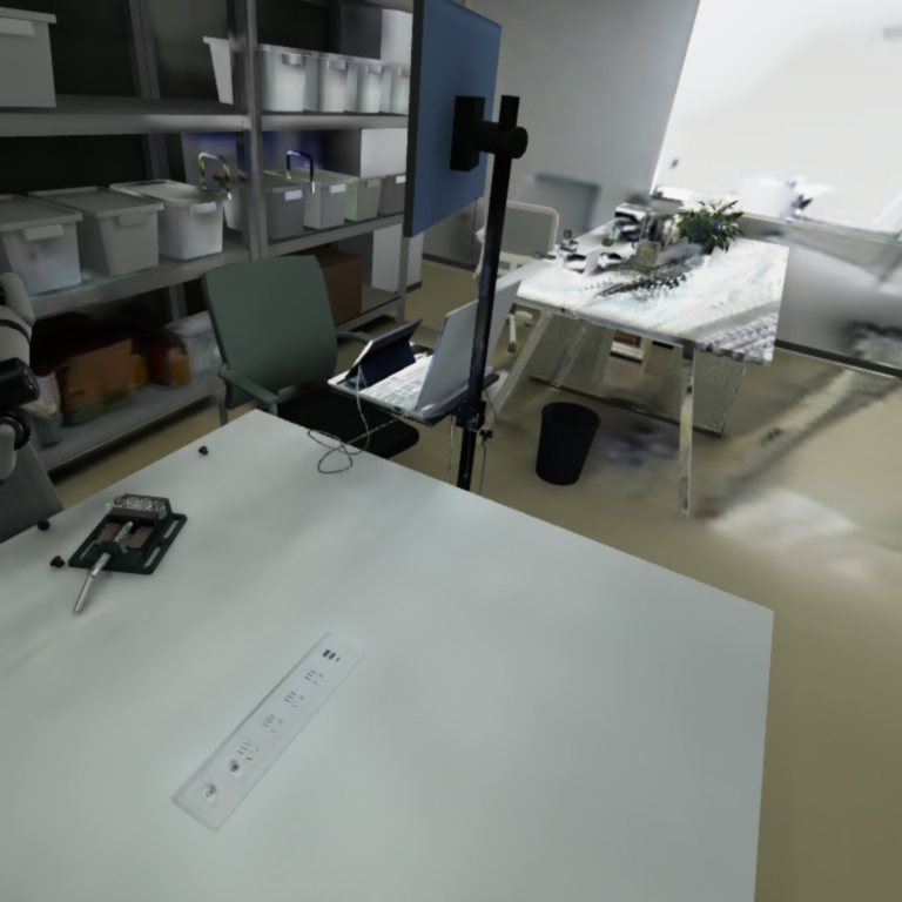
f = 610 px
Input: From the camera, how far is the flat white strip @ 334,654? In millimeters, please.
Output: Roughly 884 millimeters
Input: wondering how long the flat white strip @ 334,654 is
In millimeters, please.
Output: Roughly 289 millimeters
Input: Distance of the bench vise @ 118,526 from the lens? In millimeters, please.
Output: Roughly 1029 millimeters
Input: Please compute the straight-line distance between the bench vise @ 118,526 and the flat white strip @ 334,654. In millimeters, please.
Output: Roughly 453 millimeters
